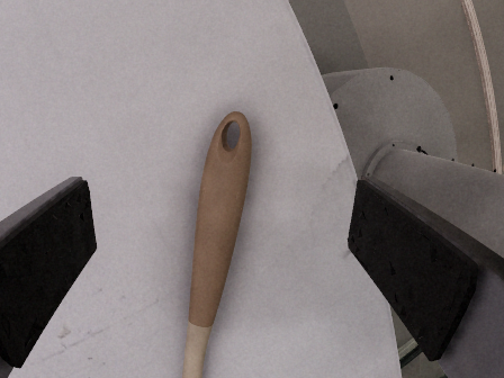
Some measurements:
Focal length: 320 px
Is it the slotted spatula at x=221, y=226 or pixel x=107, y=120 that's closer to the gripper fingers?
the slotted spatula at x=221, y=226
For pixel x=3, y=189, what's the left/right correction for the gripper?
left 4.5in
How far forward until the jaws are level with pixel x=3, y=189?
2.0in
